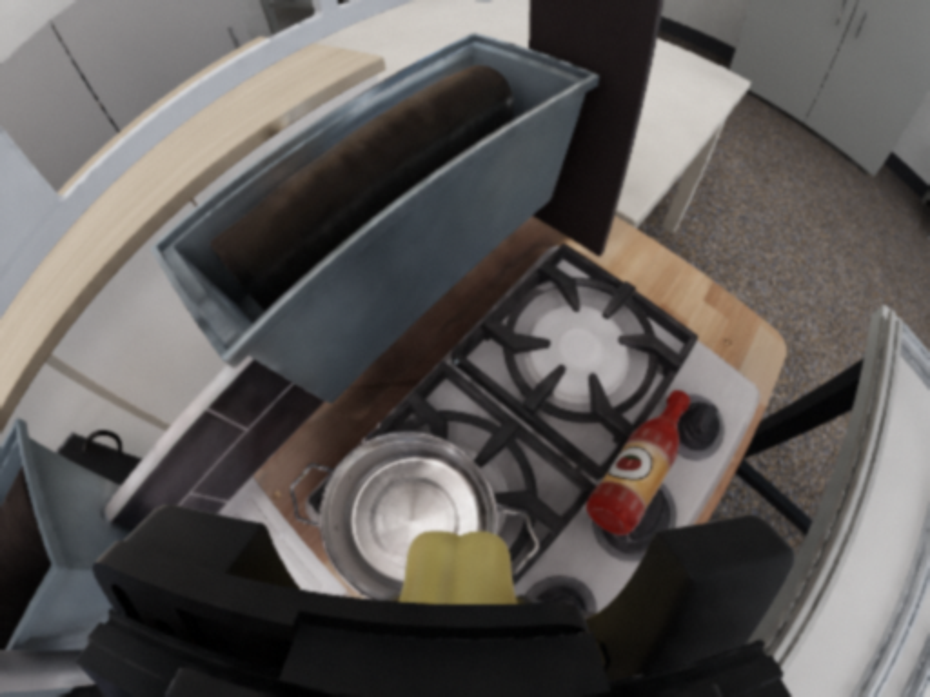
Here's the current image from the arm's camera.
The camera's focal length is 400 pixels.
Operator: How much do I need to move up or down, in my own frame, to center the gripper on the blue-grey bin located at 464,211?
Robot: 149 millimetres up
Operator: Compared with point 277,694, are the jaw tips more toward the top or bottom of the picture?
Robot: top
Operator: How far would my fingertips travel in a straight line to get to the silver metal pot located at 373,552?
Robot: approx. 98 millimetres
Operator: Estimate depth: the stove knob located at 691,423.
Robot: approx. 241 millimetres
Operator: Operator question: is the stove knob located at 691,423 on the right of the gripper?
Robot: yes
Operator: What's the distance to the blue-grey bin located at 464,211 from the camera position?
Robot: approx. 211 millimetres
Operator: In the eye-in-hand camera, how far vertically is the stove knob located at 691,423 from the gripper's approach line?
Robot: 20 millimetres up
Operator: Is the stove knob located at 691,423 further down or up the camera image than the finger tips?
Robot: up
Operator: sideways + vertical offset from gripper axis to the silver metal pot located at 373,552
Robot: 51 millimetres left, 42 millimetres down
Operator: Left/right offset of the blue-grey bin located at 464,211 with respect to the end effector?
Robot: 3 millimetres right
